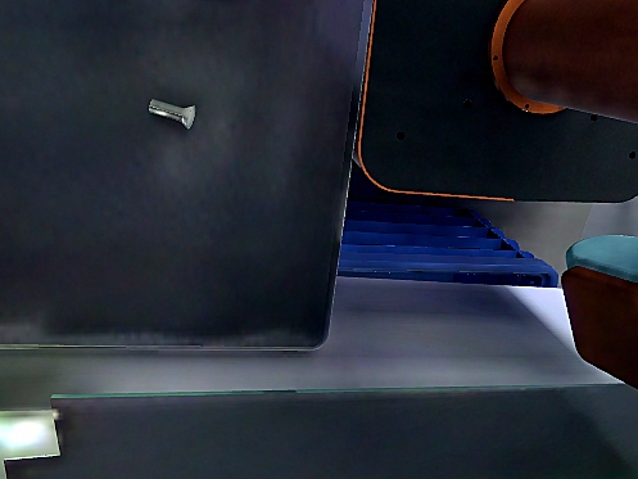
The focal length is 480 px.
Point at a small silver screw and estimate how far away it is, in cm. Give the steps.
Pixel: (161, 109)
Opposite edges: (149, 110), (193, 117)
Span in the image = √((193 - 149)² + (117 - 110)²) = 45 px
True span ≈ 1.2 cm
Depth = focal length · true span / span in the image = 480 · 1.2 / 45 = 12.8 cm
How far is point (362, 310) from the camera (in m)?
0.22
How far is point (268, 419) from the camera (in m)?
0.15
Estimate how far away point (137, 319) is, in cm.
15.7
